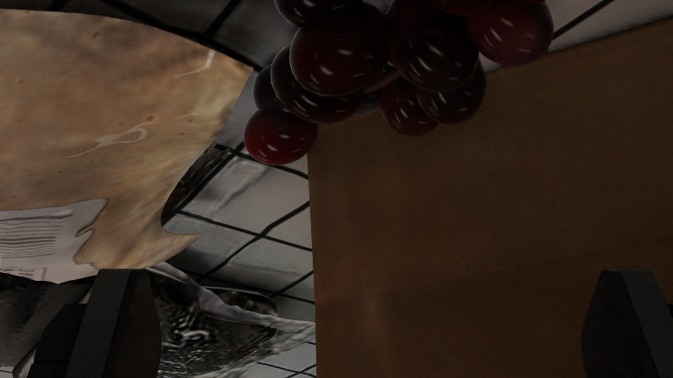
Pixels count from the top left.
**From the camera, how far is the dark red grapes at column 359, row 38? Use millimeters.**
Around 176 mm.

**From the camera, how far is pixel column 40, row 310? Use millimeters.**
Around 338 mm.

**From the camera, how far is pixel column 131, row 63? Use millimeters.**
Around 186 mm.

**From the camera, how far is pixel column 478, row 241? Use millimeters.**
Around 219 mm.

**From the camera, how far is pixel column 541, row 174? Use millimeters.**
Around 217 mm.

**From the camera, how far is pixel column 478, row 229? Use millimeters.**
Around 220 mm.

